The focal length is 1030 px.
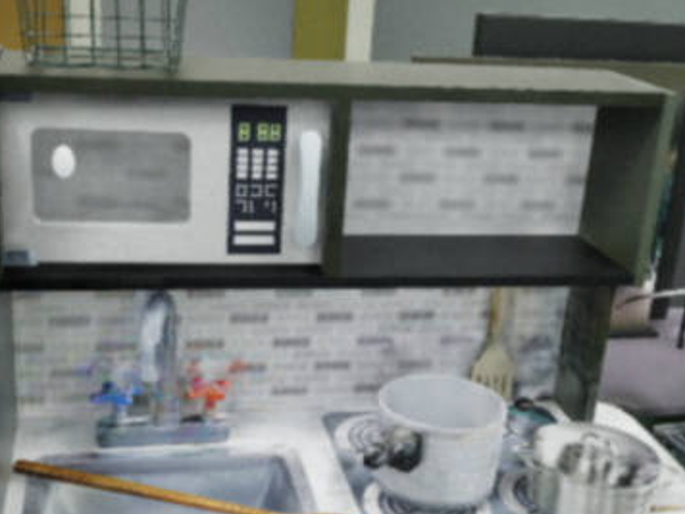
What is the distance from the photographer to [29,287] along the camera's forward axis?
0.875 m

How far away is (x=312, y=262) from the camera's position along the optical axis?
936mm

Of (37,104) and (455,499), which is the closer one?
(37,104)

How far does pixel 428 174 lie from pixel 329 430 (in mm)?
283

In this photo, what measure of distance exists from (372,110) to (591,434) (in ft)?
1.230

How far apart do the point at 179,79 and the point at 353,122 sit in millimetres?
228

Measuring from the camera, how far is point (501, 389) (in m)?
1.143

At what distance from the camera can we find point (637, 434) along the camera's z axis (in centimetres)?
111.0

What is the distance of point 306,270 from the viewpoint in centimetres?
94.2

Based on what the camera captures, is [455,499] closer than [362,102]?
Yes

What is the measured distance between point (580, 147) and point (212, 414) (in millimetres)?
469

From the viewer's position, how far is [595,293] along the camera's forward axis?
1.074 meters

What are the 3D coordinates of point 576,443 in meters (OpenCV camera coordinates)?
(0.216, 0.172, 0.948)

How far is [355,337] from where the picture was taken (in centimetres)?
110.0

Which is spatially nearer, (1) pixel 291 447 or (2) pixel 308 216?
(2) pixel 308 216

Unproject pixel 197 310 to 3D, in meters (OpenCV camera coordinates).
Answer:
(-0.148, 0.055, 1.053)

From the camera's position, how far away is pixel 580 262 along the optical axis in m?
1.020
